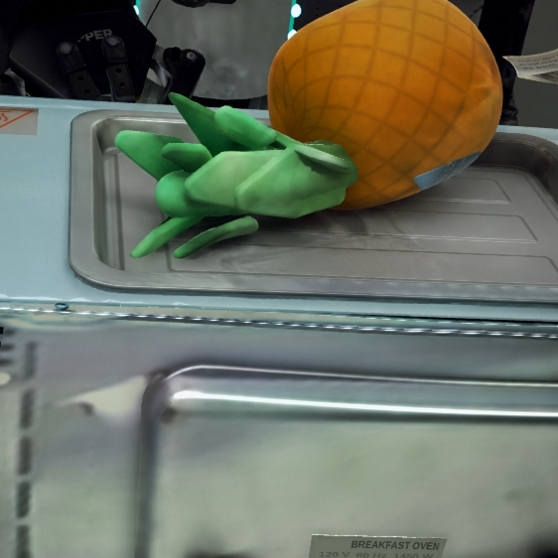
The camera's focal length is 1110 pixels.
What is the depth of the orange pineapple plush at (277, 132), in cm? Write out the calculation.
Actual size ≈ 14.5 cm
Endpoints: (150, 175), (495, 60)
Size in the image = √((495 - 150)² + (175 - 60)²) = 364 px
Distance from the camera = focal length × actual size / size in the image = 1110 × 14.5 / 364 = 44.2 cm
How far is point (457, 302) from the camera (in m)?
0.399
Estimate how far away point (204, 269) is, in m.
0.413
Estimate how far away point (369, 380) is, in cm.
40.2
